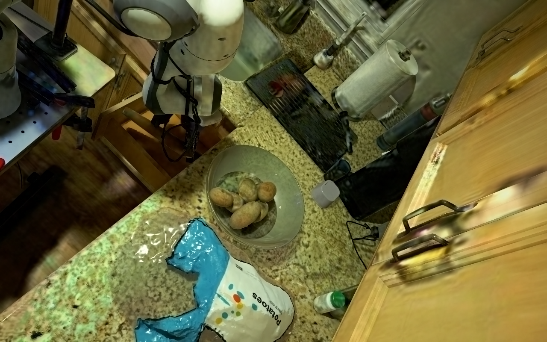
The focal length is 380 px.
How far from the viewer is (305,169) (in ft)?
4.21

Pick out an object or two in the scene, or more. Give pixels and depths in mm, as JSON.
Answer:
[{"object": "drying mat", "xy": [324, 122], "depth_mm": 1433}, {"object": "paper towel roll", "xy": [382, 63], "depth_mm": 1346}, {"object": "small container", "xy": [330, 190], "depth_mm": 1237}]

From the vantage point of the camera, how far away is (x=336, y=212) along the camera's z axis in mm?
1269

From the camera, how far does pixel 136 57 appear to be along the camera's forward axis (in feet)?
4.41

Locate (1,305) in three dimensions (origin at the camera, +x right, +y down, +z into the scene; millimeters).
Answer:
(-1016, 501, 1427)

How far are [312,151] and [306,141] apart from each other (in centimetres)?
4.2

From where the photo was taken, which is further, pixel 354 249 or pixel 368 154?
pixel 368 154

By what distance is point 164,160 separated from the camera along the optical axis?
120.6 centimetres

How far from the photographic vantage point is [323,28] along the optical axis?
5.137ft

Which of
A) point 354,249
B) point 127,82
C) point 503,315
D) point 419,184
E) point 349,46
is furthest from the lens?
point 349,46

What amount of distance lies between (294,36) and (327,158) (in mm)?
587

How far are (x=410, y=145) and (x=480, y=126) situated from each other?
42.7 centimetres

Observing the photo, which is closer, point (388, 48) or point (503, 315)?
point (503, 315)

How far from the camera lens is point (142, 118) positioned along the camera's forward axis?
108.4 cm

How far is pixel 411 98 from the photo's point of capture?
61.09 inches

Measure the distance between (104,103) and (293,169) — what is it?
90.3cm

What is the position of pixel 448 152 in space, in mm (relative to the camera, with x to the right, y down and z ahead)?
(307, -33, 669)

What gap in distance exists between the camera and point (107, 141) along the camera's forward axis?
1.77m
